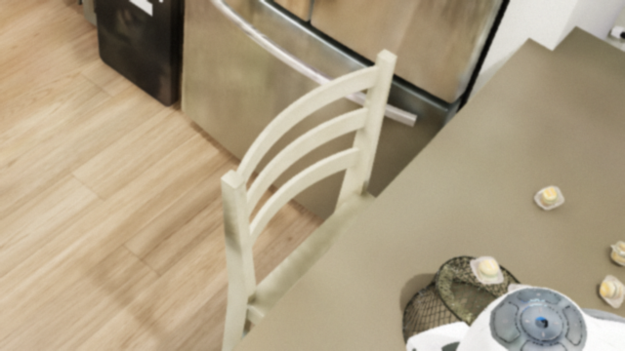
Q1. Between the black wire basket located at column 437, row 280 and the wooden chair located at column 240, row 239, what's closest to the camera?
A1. the black wire basket

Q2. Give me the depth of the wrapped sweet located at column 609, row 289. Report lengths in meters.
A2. 1.15 m

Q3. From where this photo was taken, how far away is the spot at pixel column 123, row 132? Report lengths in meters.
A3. 2.45 m

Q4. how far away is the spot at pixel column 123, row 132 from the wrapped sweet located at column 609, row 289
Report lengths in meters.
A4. 1.70 m

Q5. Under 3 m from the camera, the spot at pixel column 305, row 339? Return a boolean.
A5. true

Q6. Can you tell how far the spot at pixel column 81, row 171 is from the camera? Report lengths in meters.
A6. 2.33 m

